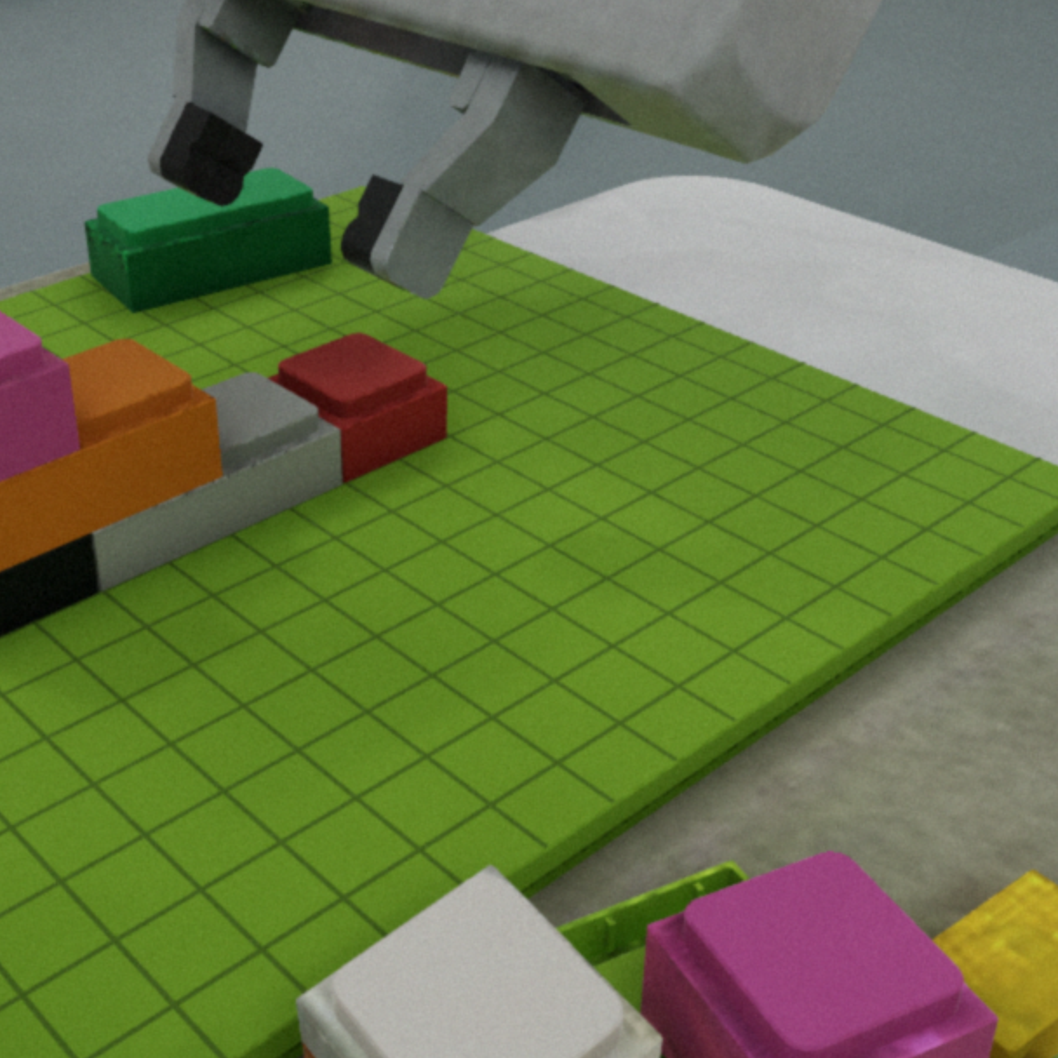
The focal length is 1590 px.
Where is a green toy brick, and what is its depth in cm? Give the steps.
Position in the image: (209, 258)
Edges: (90, 264), (328, 212)
Apparent span = √((328 - 90)² + (264 - 212)²) = 244 px
True span ≈ 7.0 cm
Distance from the camera = focal length · true span / apparent span = 1590 · 7.0 / 244 = 45.6 cm
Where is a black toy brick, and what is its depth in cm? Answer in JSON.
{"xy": [54, 575], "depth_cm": 31.6}
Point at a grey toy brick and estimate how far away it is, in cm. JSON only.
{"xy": [254, 481], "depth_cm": 34.2}
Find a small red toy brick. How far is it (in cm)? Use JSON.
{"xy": [401, 406], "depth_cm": 36.3}
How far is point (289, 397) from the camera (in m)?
0.36
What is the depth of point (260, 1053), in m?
0.23
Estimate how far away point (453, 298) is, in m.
0.45
